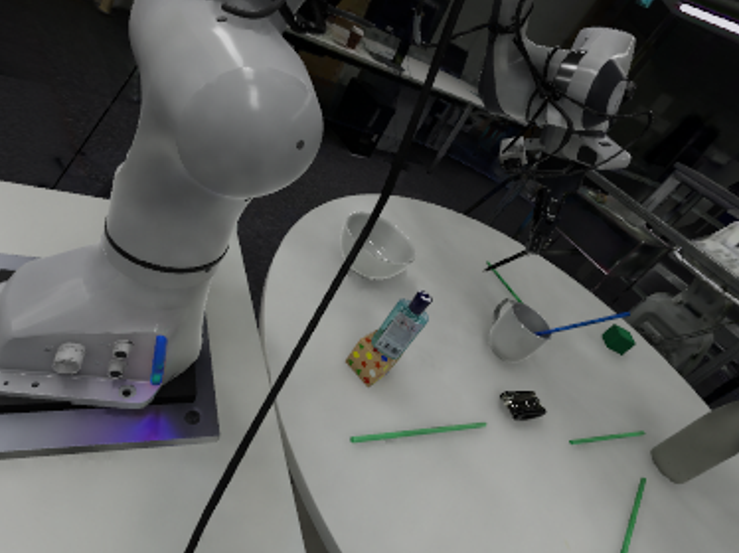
the white mug seen at column 514, row 338 → the grey bottle seen at column 686, row 461 length: 36.9 centimetres.
3D dist the teal bottle seen at column 396, row 342 to the wooden cube seen at column 368, row 364: 5.7 centimetres.
farther of the grey bottle seen at column 686, row 461 and the teal bottle seen at column 396, row 342: The grey bottle.
the wooden cube seen at column 368, row 364 depth (from camera): 63.2 centimetres.
the white mug seen at column 514, row 338/the surface at column 708, row 277 farther from lens: The surface at column 708, row 277.
